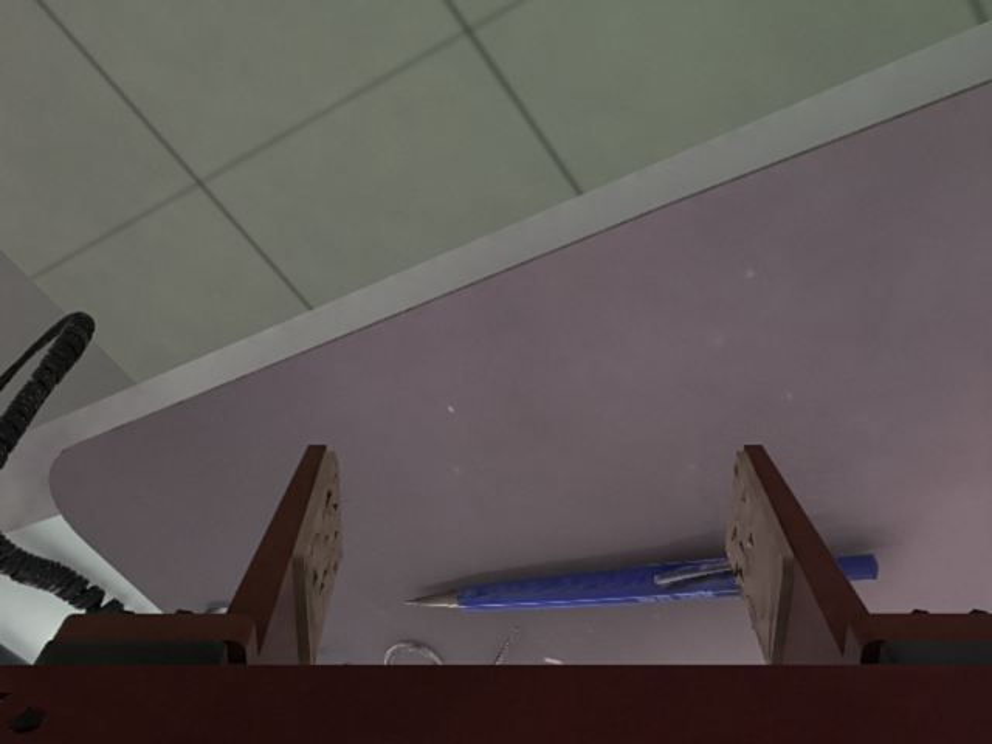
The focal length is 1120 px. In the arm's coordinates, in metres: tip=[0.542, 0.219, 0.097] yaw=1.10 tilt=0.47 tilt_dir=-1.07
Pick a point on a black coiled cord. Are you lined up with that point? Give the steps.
Black coiled cord: pixel (41, 380)
Where the gripper would land: (586, 348)
Offset right in the image ~ -0.213 m
Offset up in the image ~ -0.123 m
Image right, in the arm's axes = (cos(yaw), sin(yaw)) = (cos(1.10), sin(1.10)) = (0.454, 0.891)
Image up, in the arm's axes = (-sin(yaw), cos(yaw)) = (-0.891, 0.454)
Move = offset right * image right + offset up * image up = -0.213 * (0.454, 0.891) + (-0.123) * (-0.891, 0.454) = (0.013, -0.246) m
Target = tip + move = (0.542, 0.219) + (0.013, -0.246) = (0.555, -0.027) m
Distance to move = sqrt(0.013**2 + (-0.246)**2) = 0.246 m
Lined up (within 0.02 m)? 0.246 >= 0.02, so no
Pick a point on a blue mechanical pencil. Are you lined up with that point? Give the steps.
Blue mechanical pencil: pixel (571, 591)
Where the gripper would land: (586, 348)
Offset right in the image ~ 0.002 m
Offset up in the image ~ -0.082 m
Image right, in the arm's axes = (cos(yaw), sin(yaw)) = (cos(1.10), sin(1.10)) = (0.454, 0.891)
Image up, in the arm's axes = (-sin(yaw), cos(yaw)) = (-0.891, 0.454)
Move = offset right * image right + offset up * image up = 0.002 * (0.454, 0.891) + (-0.082) * (-0.891, 0.454) = (0.074, -0.035) m
Target = tip + move = (0.542, 0.219) + (0.074, -0.035) = (0.616, 0.184) m
Distance to move = sqrt(0.074**2 + (-0.035)**2) = 0.082 m
Lined up (within 0.02 m)? 0.082 >= 0.02, so no
